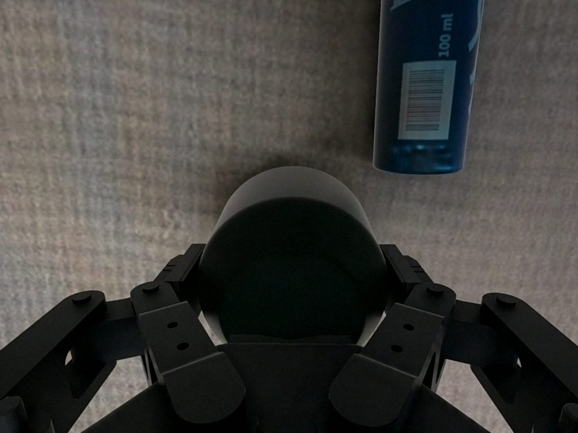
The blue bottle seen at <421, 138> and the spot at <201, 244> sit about 0.102 m from each other.
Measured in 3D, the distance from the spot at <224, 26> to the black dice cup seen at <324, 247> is 0.126 m.
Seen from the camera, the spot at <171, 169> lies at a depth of 0.187 m.
